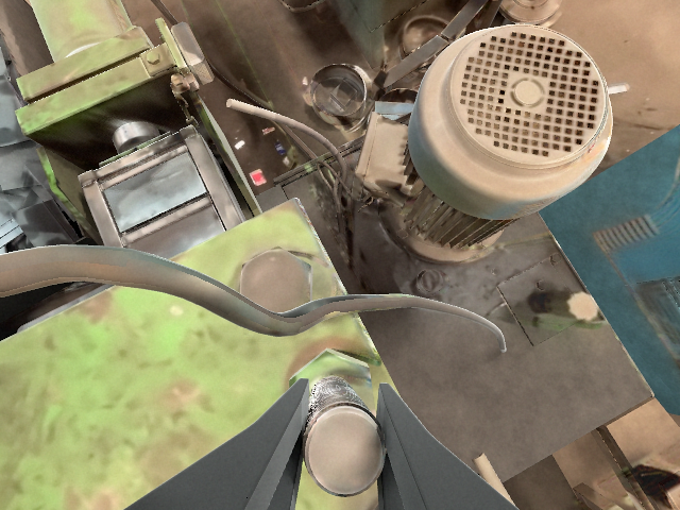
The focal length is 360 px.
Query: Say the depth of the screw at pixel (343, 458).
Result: 0.084 m.
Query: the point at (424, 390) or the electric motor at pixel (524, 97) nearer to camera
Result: Looks like the electric motor at pixel (524, 97).
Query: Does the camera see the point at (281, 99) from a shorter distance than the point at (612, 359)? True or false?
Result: False
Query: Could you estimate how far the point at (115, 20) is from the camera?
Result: Approximately 0.491 m.
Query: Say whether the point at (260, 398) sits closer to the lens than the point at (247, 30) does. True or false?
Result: True
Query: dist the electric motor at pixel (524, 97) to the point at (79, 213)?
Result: Around 0.535 m, point to point.
